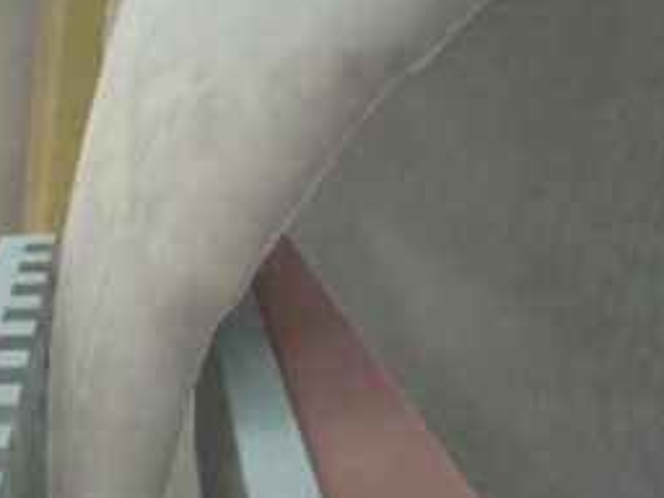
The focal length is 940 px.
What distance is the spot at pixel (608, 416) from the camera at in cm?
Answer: Around 9.6 cm.
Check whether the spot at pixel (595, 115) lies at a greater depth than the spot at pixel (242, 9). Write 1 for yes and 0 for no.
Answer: 1
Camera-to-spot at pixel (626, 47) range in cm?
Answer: Around 9.1 cm.
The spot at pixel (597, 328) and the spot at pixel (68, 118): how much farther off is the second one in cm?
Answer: Around 12.4 cm.
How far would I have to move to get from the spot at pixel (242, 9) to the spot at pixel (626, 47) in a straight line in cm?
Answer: Around 6.1 cm.
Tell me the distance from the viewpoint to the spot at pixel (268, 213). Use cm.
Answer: Around 3.8 cm.
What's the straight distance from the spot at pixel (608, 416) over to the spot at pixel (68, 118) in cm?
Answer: Around 16.0 cm.
